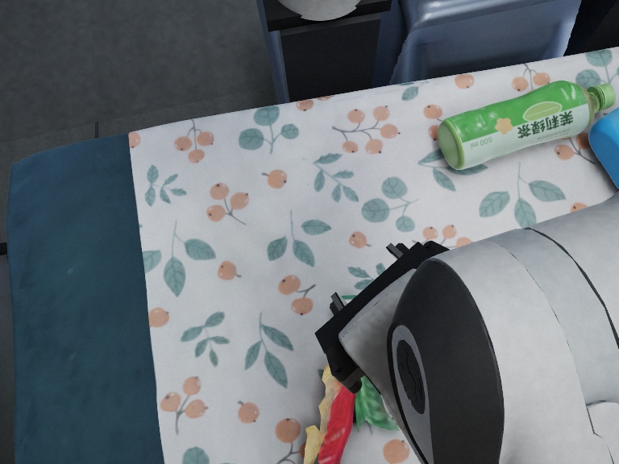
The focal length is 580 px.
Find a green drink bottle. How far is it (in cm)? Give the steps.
Location: (542, 107)
Endpoints: (440, 149), (603, 95)
Apparent size = sqrt((603 - 440)**2 + (149 - 95)**2) = 172 px
Physical size ~ 20.8 cm
Distance from the camera = focal length * physical size / apparent size = 580 * 20.8 / 172 = 70.1 cm
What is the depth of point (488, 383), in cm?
21.4
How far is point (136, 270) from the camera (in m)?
0.716
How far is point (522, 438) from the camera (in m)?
0.216
